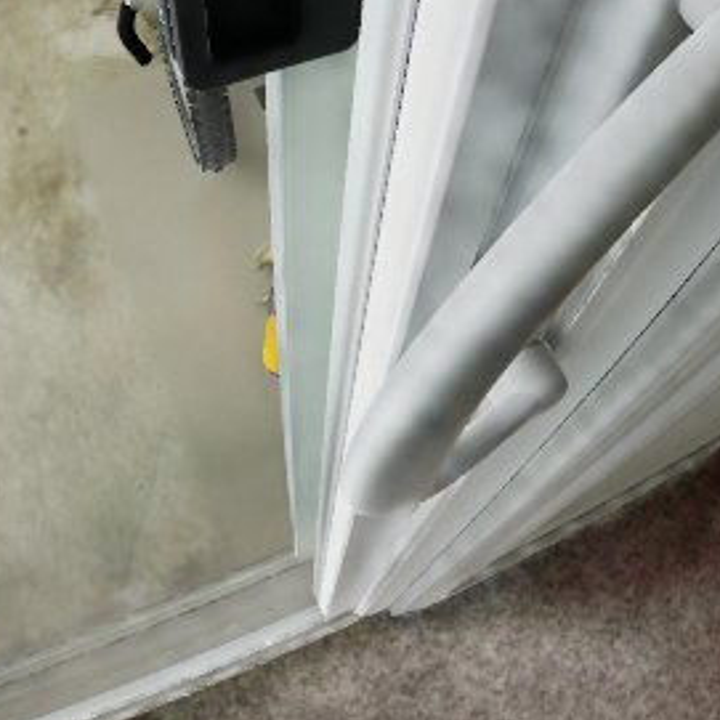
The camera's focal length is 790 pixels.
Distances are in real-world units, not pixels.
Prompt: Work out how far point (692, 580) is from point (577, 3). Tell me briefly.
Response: The distance from point (692, 580) to point (577, 3) is 119.2 cm.

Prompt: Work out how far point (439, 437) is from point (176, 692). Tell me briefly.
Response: The distance from point (439, 437) to point (176, 692) is 98.1 cm.

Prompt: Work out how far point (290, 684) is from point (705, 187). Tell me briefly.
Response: The distance from point (290, 684) to point (705, 187) is 101.3 cm.

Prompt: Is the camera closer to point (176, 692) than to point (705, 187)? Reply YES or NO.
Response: NO

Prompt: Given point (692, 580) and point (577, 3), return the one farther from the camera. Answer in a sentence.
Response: Between point (692, 580) and point (577, 3), the one lying at greater depth is point (692, 580).

